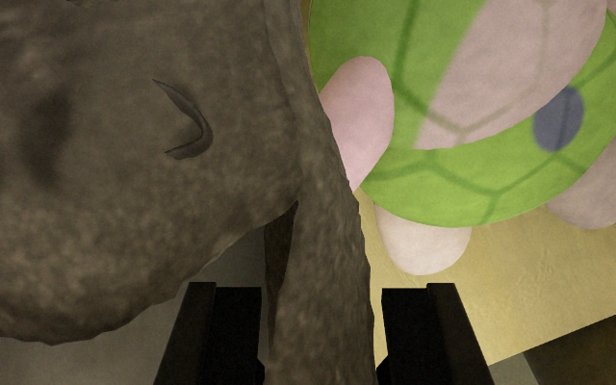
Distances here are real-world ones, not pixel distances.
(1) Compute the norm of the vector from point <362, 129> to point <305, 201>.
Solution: Just about 20.0 cm.
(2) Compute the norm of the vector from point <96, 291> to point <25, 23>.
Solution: Just about 3.7 cm.
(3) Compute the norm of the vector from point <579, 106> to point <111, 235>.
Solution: Just about 28.8 cm.
